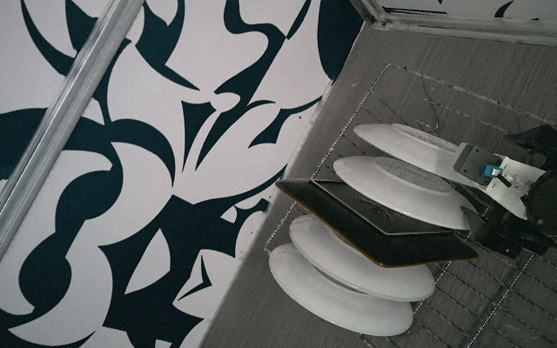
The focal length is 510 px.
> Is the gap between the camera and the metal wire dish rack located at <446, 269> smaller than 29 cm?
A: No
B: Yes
A
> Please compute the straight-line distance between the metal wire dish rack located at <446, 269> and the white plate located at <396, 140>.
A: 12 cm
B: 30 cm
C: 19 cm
C
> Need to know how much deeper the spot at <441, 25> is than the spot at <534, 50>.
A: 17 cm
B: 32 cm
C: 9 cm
A
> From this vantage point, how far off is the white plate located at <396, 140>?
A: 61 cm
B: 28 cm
A
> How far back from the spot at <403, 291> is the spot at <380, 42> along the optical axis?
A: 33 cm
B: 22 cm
A
